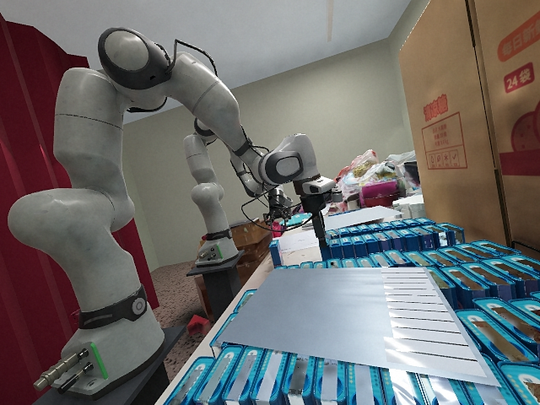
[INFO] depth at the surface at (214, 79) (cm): 49
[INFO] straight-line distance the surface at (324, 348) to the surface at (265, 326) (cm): 11
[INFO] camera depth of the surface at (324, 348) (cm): 27
